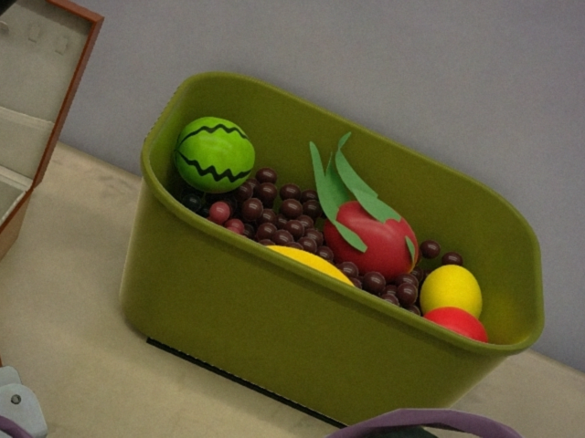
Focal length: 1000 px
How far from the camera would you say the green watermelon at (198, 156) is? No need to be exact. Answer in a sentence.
It's 0.93 meters away.
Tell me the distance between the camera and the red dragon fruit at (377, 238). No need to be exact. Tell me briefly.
0.96 meters or so.
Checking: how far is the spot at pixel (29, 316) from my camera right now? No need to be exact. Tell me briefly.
0.87 meters from the camera.
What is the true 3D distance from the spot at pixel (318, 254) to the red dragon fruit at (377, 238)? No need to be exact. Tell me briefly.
Roughly 0.06 meters in a straight line.
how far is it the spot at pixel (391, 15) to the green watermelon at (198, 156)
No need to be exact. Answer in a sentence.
My estimate is 0.23 meters.
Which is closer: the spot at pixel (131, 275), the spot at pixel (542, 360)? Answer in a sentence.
The spot at pixel (131, 275) is closer.
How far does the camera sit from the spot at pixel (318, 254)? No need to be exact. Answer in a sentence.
That's 0.96 meters.
